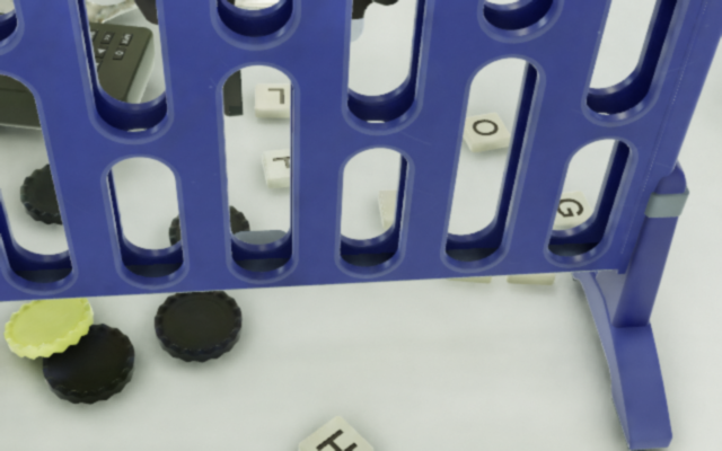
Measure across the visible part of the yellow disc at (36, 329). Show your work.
Real span ≈ 3.2 cm
Opposite edges: (5, 341), (92, 310)
Span in pixels = √((92 − 5)² + (341 − 310)²) = 92 px
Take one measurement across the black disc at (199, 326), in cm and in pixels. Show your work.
Real span ≈ 3.2 cm
Opposite edges: (154, 326), (242, 326)
Span in pixels = 242 − 154 = 88 px
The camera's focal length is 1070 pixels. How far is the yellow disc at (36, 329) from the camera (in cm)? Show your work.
Depth = focal length × real span / span in pixels = 1070 × 3.2 / 92 = 37.2 cm
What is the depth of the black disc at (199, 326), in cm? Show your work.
Depth = focal length × real span / span in pixels = 1070 × 3.2 / 88 = 38.9 cm
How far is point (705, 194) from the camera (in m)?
0.465
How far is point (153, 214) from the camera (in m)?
0.440
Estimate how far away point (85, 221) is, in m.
0.320
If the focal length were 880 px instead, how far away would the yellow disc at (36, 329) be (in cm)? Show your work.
Depth = focal length × real span / span in pixels = 880 × 3.2 / 92 = 30.6 cm
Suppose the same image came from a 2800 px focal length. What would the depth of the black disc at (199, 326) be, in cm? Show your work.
Depth = focal length × real span / span in pixels = 2800 × 3.2 / 88 = 101.8 cm
